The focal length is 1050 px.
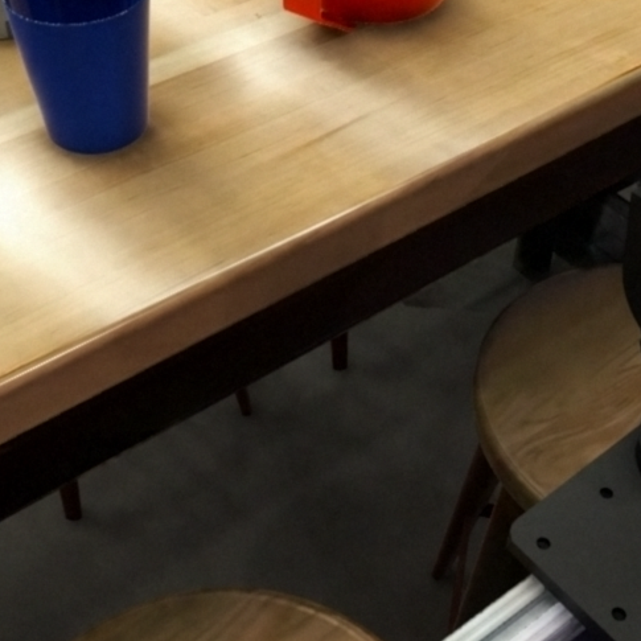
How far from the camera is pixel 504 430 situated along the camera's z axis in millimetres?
882

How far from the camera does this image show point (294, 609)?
2.528ft

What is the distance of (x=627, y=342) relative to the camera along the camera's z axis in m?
0.948

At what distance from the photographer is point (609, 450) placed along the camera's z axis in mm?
484

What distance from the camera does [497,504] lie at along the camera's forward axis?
2.978 feet

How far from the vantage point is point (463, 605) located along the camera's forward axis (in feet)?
3.292

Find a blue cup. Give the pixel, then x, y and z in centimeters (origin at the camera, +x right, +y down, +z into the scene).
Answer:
[89, 53], at (-12.6, -14.5, 55.8)

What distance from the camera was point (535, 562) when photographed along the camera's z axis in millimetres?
445

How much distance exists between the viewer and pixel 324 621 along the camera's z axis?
30.10 inches
